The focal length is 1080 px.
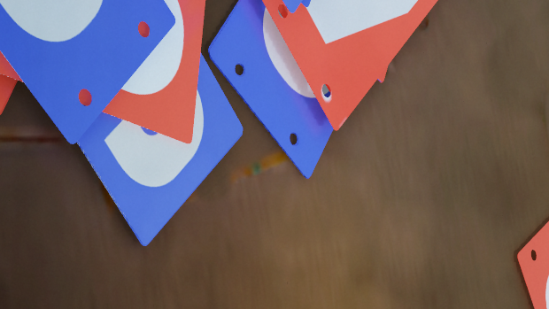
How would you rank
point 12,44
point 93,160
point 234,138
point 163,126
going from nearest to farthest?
point 12,44
point 93,160
point 163,126
point 234,138

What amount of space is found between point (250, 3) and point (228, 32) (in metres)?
0.022

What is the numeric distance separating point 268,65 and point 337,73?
42mm

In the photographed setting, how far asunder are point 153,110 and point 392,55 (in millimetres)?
166

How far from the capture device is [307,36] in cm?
49.2

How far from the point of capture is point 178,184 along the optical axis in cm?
42.5

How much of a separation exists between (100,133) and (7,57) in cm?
4.9

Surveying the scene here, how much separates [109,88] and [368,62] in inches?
6.58

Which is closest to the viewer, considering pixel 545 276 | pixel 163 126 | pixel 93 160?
pixel 93 160

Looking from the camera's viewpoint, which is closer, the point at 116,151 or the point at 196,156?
the point at 116,151

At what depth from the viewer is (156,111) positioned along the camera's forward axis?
419mm

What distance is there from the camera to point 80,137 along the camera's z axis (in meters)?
0.385

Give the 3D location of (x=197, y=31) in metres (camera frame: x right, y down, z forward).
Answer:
(-0.032, -0.051, 0.443)

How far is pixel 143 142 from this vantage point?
414 millimetres

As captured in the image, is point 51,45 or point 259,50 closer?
point 51,45

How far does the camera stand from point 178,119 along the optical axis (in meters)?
0.428

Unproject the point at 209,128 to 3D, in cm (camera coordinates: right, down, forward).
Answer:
(-2.7, -1.1, 44.4)

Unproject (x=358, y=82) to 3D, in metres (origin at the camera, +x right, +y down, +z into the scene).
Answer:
(0.040, -0.034, 0.516)

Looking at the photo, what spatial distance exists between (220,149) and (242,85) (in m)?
0.033

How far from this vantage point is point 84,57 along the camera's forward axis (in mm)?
391

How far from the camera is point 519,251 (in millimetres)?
621

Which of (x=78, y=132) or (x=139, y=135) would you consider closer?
(x=78, y=132)

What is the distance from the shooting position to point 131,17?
0.412m
